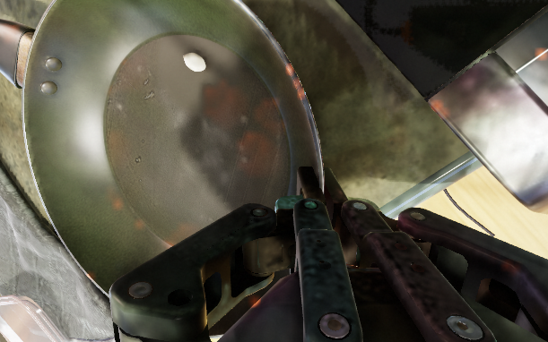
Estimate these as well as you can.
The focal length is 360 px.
Q1. Where along the depth axis is the clear container lid at (x=3, y=319), counting from the camera?
A1. ~15.8 inches

Q2. in the picture how much farther away the surface at (x=488, y=216) is than the surface at (x=165, y=220)
A2. ~31.4 inches

Q3. How far is the surface at (x=128, y=143) from where the picture was taken?
A3. ~9.4 inches

Q4. How far apart are the surface at (x=100, y=312) and the clear container lid at (x=3, y=319) in real space, point to point?
A4. ~6.8 inches

Q5. How far is the surface at (x=348, y=311) to the surface at (x=467, y=132)?
A5. ~4.6 inches

Q6. Work out how much farther the surface at (x=100, y=312) lies from the camera than the surface at (x=348, y=311) does.
A6. ~9.8 inches

Q7. What's the distance from my viewpoint to the surface at (x=467, y=132)?
A7. ~6.3 inches

Q8. Depth reading at the surface at (x=135, y=81)?
A8. ~8.7 inches

